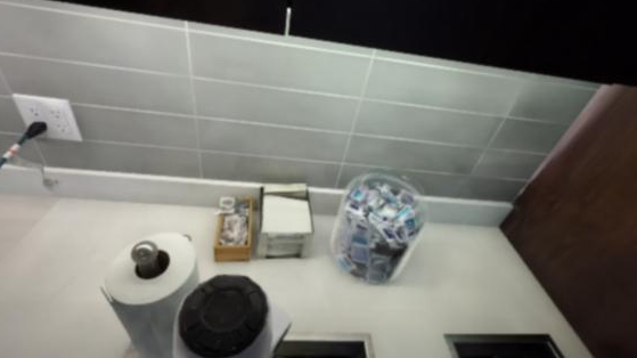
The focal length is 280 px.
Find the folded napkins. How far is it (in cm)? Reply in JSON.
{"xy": [283, 192], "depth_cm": 81.0}
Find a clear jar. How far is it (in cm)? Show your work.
Pixel: (381, 251)
Endpoints: (350, 278), (403, 173)
Size in the image = sqrt((403 - 350)^2 + (278 - 173)^2) = 118 px
Physical size ≈ 30.4 cm
Distance from the camera = focal length * physical size / size in the image = 280 * 30.4 / 118 = 72.1 cm
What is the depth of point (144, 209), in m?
0.84
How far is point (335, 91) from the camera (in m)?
0.70
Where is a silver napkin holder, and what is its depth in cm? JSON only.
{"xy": [263, 241], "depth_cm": 71.5}
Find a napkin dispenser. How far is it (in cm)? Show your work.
Pixel: (290, 218)
Endpoints: (263, 214), (309, 214)
Size in the image = 309 - 263 = 46 px
Physical size ≈ 12.4 cm
Distance from the camera = focal length * physical size / size in the image = 280 * 12.4 / 46 = 75.5 cm
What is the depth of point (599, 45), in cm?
31.8
